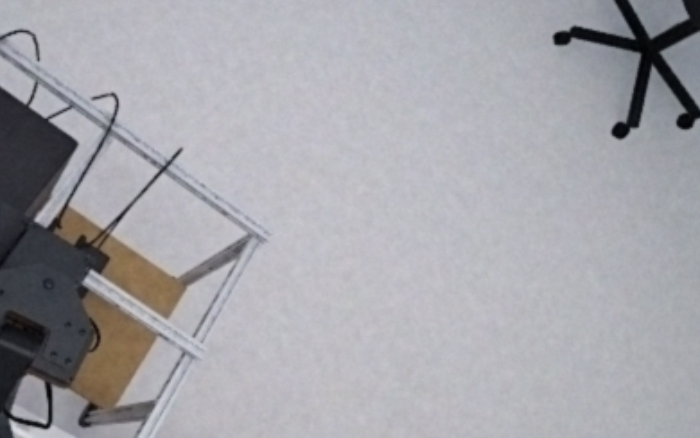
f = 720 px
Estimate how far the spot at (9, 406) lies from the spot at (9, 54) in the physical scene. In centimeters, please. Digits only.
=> 48.3
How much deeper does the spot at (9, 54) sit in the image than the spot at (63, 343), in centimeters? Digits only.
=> 44.3
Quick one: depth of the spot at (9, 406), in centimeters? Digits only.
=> 85.9
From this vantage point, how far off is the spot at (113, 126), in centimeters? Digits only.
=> 103.4
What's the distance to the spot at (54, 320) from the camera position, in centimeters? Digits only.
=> 53.8
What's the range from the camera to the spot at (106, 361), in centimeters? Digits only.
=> 131.3
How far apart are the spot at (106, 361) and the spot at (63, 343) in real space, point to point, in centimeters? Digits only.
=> 82.7
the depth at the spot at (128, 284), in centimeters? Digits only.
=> 136.9
